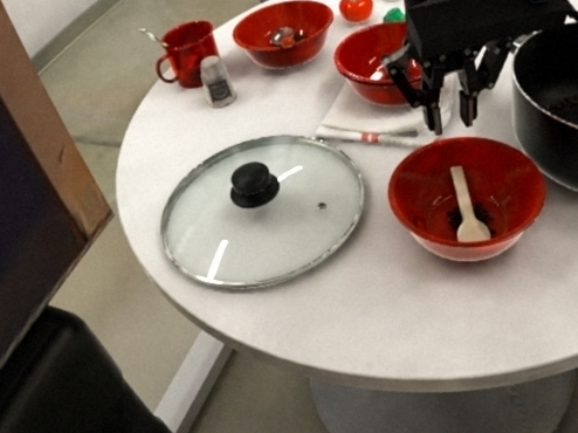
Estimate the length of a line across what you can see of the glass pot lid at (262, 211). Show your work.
True size ≈ 24.2 cm
Edge pixels: (162, 245), (361, 178)
Size in the image = √((361 − 162)² + (245 − 178)²) = 210 px
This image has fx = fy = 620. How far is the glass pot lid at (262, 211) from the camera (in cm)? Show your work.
Distance from the camera = focal length × true size / size in the image = 620 × 24.2 / 210 = 71.4 cm
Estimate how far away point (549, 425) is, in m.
1.196
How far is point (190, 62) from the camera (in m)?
0.911
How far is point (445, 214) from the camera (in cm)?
67.0
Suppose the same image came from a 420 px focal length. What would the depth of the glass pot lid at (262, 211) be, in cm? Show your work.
Distance from the camera = focal length × true size / size in the image = 420 × 24.2 / 210 = 48.4 cm
